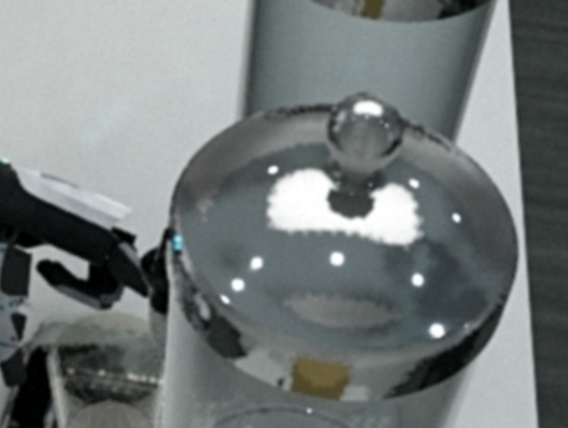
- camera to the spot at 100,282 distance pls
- 95.8 cm
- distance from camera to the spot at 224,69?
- 131.4 cm
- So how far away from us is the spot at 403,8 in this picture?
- 59.3 cm
